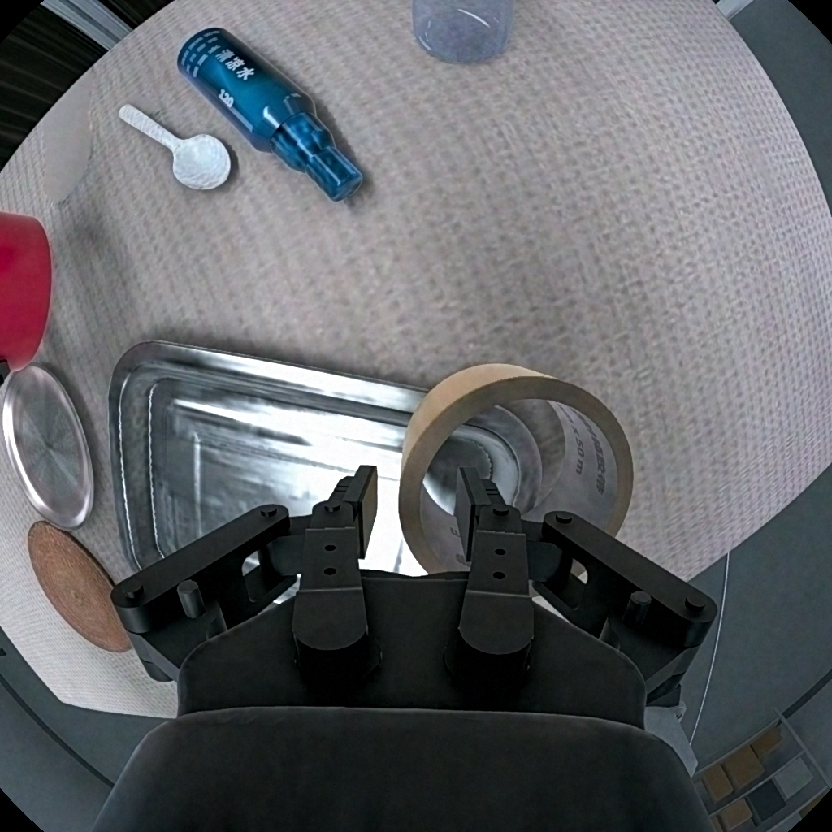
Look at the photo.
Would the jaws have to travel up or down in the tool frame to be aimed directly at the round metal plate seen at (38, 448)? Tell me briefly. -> You'd move down.
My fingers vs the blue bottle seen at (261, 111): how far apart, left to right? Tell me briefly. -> Best guess: 2.9 in left.
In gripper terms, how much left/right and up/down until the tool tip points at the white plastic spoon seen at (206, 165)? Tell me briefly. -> It needs 4.9 in left and 6.7 in up.
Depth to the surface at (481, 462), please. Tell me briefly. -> 8.2 in or so.
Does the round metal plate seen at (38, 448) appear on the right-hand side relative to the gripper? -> no
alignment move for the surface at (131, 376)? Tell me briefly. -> 6.6 in left and 1.8 in up in the gripper's frame.
